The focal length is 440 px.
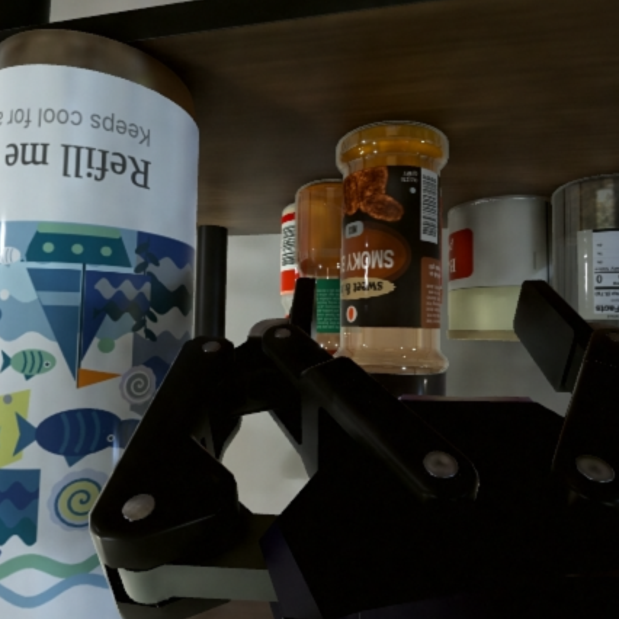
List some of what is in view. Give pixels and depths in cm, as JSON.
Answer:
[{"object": "brown spice jar", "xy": [372, 249], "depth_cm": 20.0}]

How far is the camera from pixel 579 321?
127 millimetres

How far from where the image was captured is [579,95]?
17.7cm

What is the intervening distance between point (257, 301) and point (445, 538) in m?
0.501

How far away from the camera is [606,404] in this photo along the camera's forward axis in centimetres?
8.6

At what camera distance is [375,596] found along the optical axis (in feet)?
0.203

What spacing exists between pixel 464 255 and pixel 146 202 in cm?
24.5

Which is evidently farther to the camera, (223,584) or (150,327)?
(150,327)

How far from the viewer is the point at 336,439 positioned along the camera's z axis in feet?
0.345

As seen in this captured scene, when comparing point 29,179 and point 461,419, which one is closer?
point 461,419

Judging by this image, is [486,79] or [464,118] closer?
[486,79]

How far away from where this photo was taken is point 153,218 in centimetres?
14.9

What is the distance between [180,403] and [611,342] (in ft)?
0.351

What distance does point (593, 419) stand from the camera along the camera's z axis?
3.25 inches

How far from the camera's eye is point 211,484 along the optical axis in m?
0.079

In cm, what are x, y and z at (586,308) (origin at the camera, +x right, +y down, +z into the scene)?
(16.5, -0.1, 26.2)

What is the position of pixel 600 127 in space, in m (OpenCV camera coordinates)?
(0.137, -0.086, 0.204)

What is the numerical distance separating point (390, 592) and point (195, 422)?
48 millimetres
